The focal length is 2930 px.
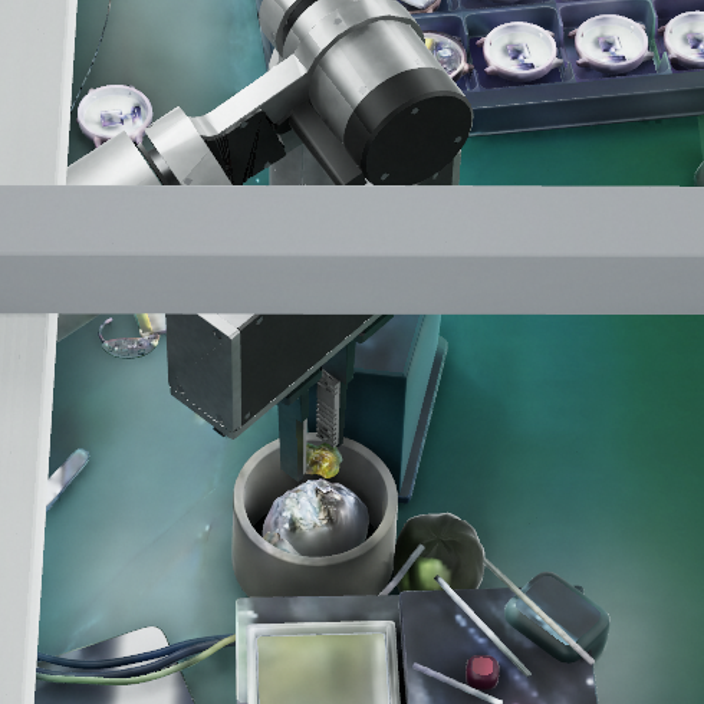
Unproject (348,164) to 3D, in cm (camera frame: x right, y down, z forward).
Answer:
(-0.1, -7.8, 121.8)

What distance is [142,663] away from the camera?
4.996 feet

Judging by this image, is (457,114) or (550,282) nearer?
(550,282)

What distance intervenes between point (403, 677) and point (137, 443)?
266 mm

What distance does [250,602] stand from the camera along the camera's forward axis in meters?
1.456

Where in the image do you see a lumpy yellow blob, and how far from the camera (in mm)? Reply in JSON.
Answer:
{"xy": [329, 467], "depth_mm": 1506}

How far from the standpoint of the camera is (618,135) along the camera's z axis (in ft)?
5.851

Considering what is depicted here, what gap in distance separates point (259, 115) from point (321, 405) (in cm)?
29.9

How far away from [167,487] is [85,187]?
0.684m

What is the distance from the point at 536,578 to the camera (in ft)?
4.751

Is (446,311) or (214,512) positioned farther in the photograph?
(214,512)

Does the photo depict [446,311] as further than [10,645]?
Yes

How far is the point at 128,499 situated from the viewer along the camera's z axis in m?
1.601

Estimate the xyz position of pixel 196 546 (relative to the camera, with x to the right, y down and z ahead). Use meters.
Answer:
(-0.084, 0.105, 1.582)

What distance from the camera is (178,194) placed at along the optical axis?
3.065ft

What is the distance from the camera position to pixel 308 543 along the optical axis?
1.543 meters

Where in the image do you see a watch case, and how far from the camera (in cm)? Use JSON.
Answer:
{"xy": [605, 55], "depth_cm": 181.6}

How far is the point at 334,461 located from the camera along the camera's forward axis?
1.509 m

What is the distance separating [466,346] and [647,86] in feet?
0.725
